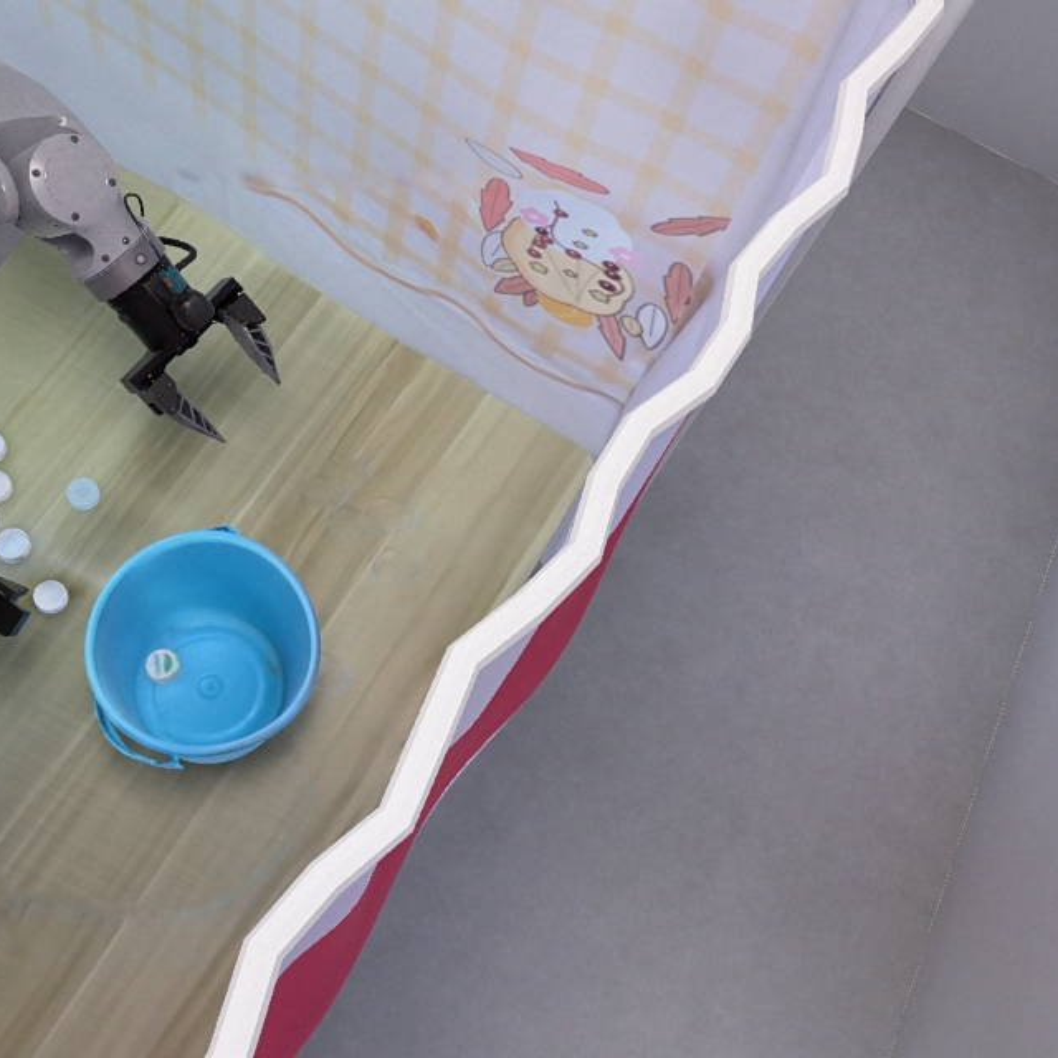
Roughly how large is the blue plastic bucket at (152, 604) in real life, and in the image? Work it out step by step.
True span ≈ 20.5 cm
Edges: (86, 669), (318, 625)
Span in pixels = √((318 - 86)² + (669 - 625)²) = 236 px
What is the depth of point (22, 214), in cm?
113.0
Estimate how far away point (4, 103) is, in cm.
114.9
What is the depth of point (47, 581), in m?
1.36
